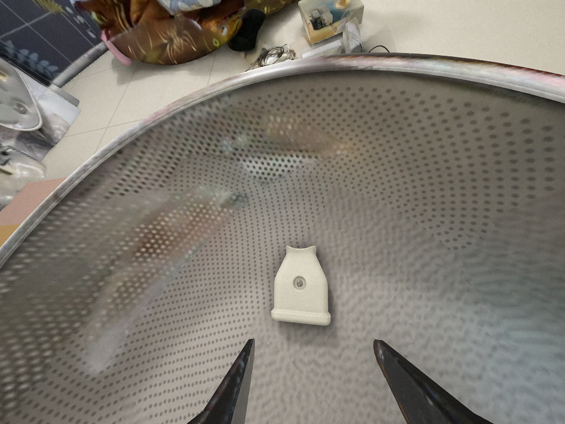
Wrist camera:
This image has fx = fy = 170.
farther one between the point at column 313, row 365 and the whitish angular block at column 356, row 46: the whitish angular block at column 356, row 46
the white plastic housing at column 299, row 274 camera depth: 11.2 centimetres
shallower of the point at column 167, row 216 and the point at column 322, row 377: the point at column 322, row 377
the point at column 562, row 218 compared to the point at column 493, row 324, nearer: the point at column 562, row 218
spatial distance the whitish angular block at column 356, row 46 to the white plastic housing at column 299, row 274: 79.8 centimetres
